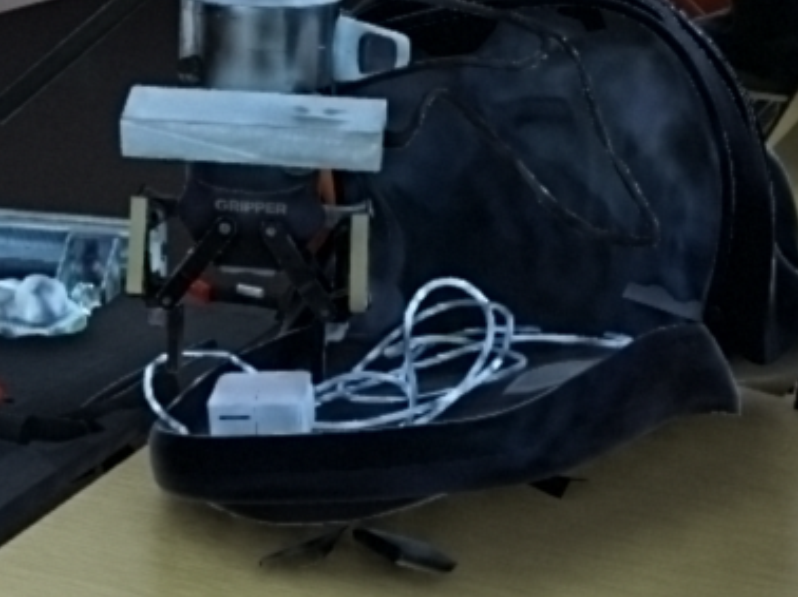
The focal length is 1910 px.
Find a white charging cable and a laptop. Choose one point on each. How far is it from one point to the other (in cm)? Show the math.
White charging cable: at (340, 382), depth ≈ 117.8 cm
Laptop: at (771, 112), depth ≈ 203.4 cm
Offset in the image plane ≈ 59.9 cm
Depth offset = 203.4 - 117.8 = 85.6 cm
Distance = √(offset in the image plane² + depth offset²) = √(59.9² + 85.6²) = 104.5 cm
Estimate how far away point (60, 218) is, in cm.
148.9
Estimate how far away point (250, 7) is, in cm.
100.2
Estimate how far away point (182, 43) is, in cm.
104.0
